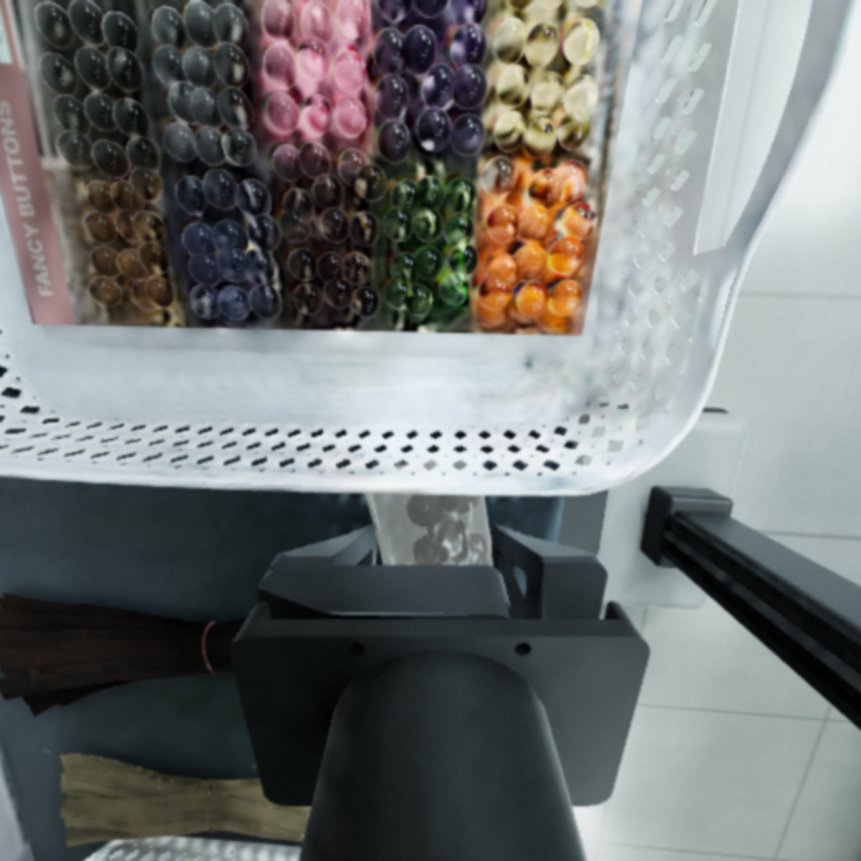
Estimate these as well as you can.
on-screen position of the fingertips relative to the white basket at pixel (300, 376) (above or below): below
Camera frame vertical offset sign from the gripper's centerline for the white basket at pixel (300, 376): up
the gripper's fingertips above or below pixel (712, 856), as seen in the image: above
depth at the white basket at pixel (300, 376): 20.7 cm
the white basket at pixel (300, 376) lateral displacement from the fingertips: 6.8 cm left
